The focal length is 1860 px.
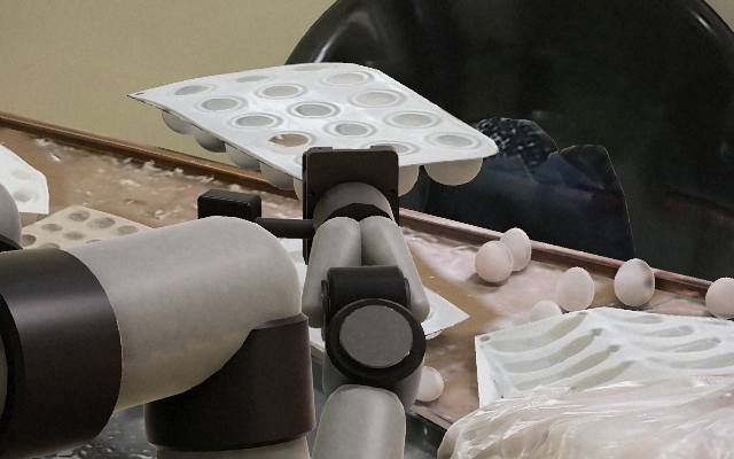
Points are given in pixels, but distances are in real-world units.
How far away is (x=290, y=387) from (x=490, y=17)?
84.15 inches

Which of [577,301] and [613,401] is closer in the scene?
[613,401]

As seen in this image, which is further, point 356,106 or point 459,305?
point 459,305

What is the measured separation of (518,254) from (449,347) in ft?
0.652

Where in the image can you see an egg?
(641, 279)

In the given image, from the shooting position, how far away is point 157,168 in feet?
7.378

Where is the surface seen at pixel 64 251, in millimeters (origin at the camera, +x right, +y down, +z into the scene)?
(-140, 10, 862)

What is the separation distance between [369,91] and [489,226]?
133.3 cm

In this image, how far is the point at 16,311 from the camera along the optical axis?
80.7cm

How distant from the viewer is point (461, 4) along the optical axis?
117.47 inches

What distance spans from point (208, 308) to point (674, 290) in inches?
45.85

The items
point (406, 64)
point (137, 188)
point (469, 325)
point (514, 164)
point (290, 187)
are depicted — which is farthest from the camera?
point (406, 64)

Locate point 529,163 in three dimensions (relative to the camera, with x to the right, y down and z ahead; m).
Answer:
(0.245, -0.100, 2.816)

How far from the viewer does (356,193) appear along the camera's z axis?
1.293 m

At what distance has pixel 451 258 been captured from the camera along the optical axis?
6.709 ft

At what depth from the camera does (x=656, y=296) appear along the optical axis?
1980 millimetres

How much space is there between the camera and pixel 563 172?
2767 millimetres

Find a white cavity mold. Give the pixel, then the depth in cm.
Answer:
(250, 129), 147.1 cm

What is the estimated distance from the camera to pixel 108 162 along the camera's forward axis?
88.91 inches
